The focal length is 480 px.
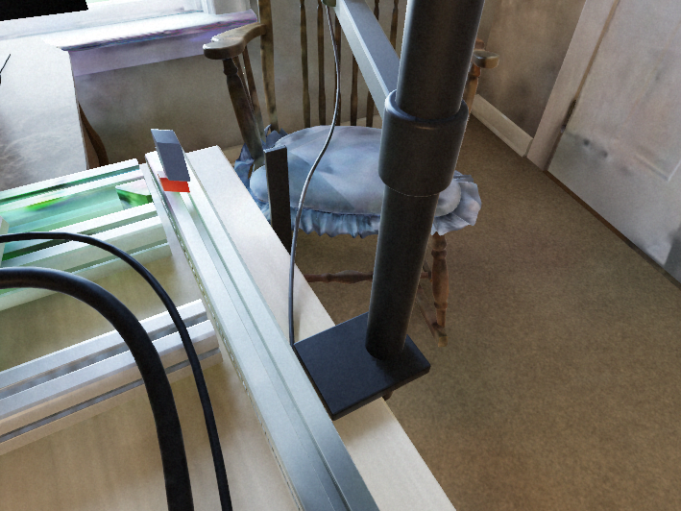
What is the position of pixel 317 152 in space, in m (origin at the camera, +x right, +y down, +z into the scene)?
(-0.048, -0.215, 0.997)

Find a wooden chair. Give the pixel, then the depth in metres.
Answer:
[244,104], 0.913 metres

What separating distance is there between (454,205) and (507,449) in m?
0.554

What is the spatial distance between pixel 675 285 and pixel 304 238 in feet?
3.589

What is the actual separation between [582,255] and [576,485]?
703 mm

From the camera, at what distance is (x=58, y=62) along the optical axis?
105.5cm

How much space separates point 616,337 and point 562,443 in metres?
0.363

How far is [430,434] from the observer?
1058 millimetres

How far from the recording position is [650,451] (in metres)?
1.040

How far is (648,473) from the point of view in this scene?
100.9 centimetres

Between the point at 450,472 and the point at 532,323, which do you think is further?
the point at 532,323

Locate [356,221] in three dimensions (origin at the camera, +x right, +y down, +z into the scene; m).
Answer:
(0.031, -0.064, 0.897)

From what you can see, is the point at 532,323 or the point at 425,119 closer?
the point at 425,119

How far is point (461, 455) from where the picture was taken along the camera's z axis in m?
1.028

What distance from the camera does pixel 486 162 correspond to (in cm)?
175.7

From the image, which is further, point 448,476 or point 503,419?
point 503,419

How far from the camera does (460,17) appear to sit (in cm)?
19.3

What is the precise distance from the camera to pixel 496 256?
1.433 meters
